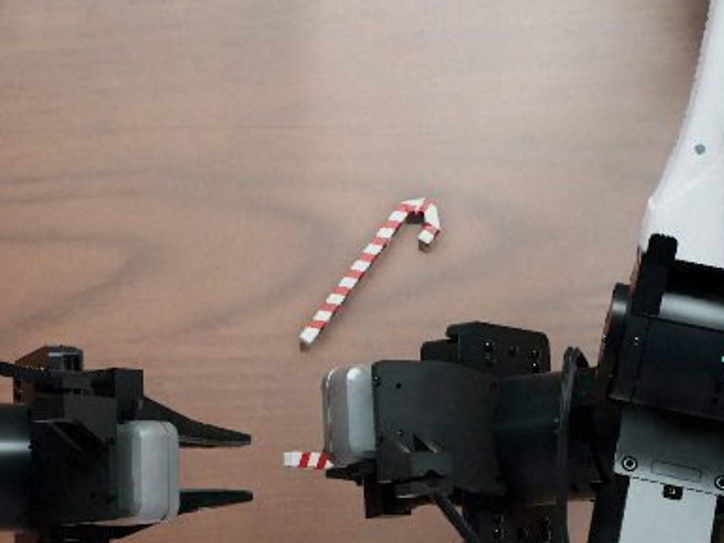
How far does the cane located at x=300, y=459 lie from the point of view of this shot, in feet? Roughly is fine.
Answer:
4
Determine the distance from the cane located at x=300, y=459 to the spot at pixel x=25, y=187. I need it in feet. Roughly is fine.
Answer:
1
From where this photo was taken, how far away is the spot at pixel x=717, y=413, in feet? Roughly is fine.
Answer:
4
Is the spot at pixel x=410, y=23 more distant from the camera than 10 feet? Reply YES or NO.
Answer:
NO.
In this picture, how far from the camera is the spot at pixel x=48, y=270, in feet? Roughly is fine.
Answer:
5
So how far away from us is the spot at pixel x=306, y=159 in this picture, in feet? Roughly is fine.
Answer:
5
